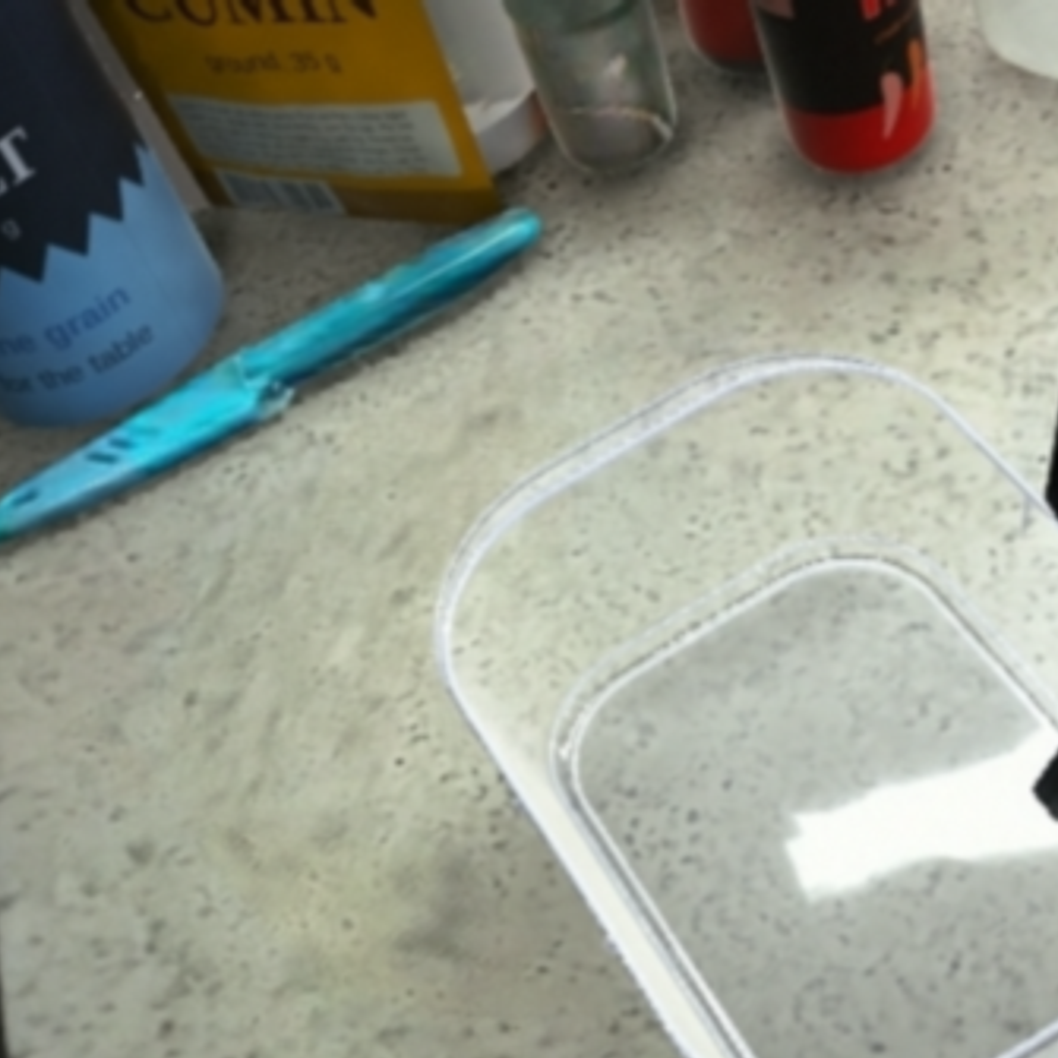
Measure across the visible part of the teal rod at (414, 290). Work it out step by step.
Actual size ≈ 9.9 cm
Edge pixels: (247, 385), (539, 221)
Size in pixels = √((539 - 247)² + (385 - 221)²) = 335 px
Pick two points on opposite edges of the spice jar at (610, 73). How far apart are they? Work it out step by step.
Actual size ≈ 3.9 cm
Edge pixels: (537, 91), (665, 61)
Size in pixels = √((665 - 537)² + (91 - 61)²) = 131 px
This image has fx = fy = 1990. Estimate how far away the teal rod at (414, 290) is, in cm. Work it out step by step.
Depth = focal length · actual size / size in pixels = 1990 · 9.9 / 335 = 58.8 cm
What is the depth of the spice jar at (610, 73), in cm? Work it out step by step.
Depth = focal length · actual size / size in pixels = 1990 · 3.9 / 131 = 59.2 cm
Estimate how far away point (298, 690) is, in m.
0.524
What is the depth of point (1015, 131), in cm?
58.4
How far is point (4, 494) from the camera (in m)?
0.592
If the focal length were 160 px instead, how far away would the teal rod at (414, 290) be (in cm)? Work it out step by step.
Depth = focal length · actual size / size in pixels = 160 · 9.9 / 335 = 4.7 cm
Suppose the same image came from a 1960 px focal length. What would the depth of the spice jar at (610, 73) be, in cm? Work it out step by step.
Depth = focal length · actual size / size in pixels = 1960 · 3.9 / 131 = 58.4 cm
